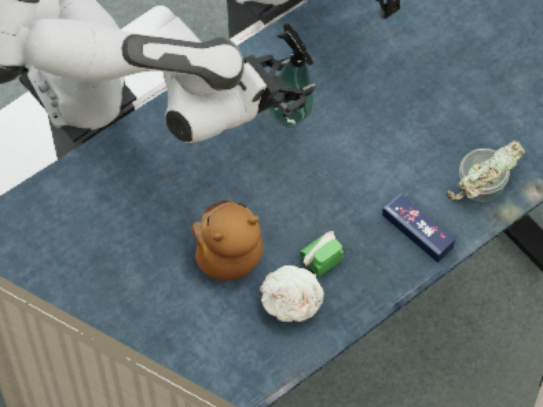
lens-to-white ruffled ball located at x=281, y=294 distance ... 4.0 m.
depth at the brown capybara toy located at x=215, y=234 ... 4.0 m.
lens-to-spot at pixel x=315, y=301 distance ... 4.0 m.
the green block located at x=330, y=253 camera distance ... 4.1 m.
